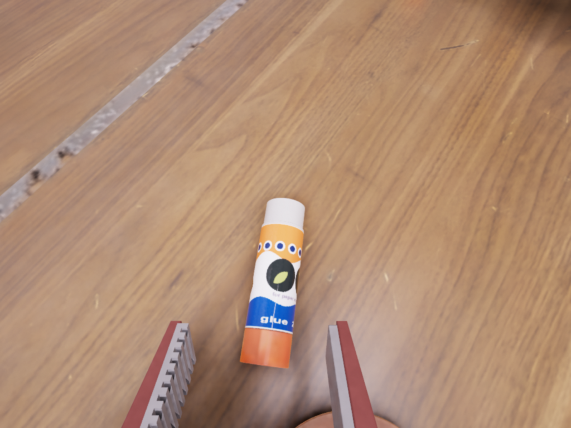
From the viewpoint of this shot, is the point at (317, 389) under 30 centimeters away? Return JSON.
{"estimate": true}

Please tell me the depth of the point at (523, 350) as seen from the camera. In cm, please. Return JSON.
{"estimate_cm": 19.6}

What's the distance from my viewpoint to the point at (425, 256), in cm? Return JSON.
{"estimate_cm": 21.9}

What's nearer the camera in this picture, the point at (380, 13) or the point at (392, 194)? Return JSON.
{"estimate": "point at (392, 194)"}

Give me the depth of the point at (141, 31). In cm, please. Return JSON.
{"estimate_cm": 30.4}

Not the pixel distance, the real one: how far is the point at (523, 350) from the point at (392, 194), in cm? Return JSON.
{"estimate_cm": 12.0}

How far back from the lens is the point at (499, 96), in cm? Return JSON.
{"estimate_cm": 27.2}

